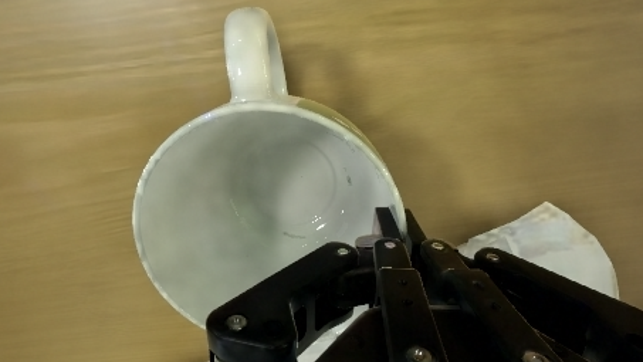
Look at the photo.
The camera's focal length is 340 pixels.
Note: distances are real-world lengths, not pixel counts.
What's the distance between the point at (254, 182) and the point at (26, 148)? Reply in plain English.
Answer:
They're about 152 mm apart.
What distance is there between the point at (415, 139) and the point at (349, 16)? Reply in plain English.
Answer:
Best guess: 82 mm.
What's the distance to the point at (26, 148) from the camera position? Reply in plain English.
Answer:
Its depth is about 230 mm.
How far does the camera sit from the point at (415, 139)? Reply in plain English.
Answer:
Somewhere near 222 mm.
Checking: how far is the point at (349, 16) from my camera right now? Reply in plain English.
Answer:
Maybe 201 mm.
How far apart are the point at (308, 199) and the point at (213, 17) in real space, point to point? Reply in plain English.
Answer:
Looks like 120 mm.
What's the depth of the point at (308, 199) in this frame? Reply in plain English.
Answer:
That's 230 mm.
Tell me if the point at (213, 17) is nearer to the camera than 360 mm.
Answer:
yep
